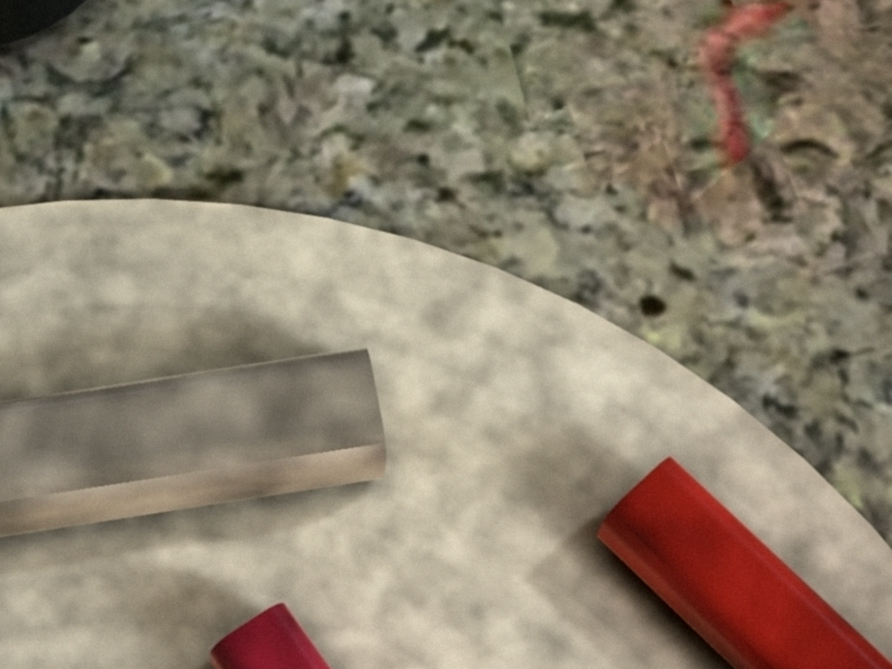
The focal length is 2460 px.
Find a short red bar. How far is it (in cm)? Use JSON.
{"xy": [713, 548], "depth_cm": 47.7}
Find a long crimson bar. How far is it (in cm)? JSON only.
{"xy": [248, 657], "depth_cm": 47.0}
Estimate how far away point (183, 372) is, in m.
0.511
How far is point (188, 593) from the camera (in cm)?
49.2
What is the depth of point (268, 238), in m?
0.524
